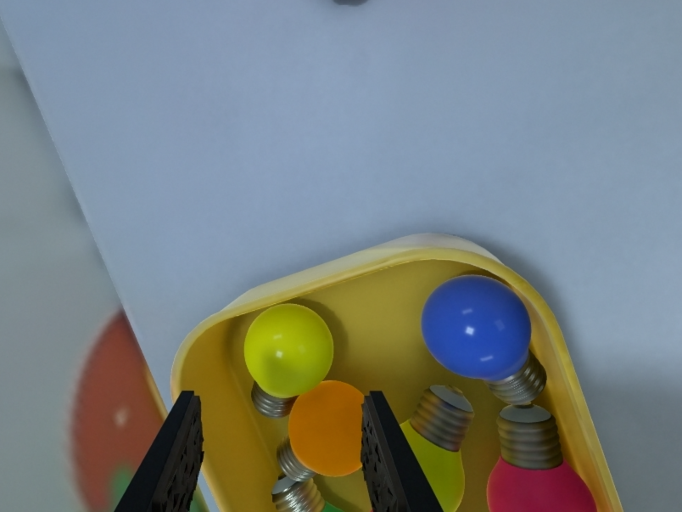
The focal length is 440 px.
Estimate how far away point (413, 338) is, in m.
0.219
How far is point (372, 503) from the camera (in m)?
0.123
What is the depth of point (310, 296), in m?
0.228
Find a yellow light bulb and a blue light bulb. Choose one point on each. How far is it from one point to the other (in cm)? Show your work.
Yellow light bulb: pixel (276, 362), depth ≈ 19.3 cm
Blue light bulb: pixel (465, 338), depth ≈ 17.0 cm
Offset across the image ≈ 7.5 cm
Depth offset = 19.3 − 17.0 = 2.3 cm
Total distance = √(offset across the image² + depth offset²) = √(7.5² + 2.3²) = 7.8 cm
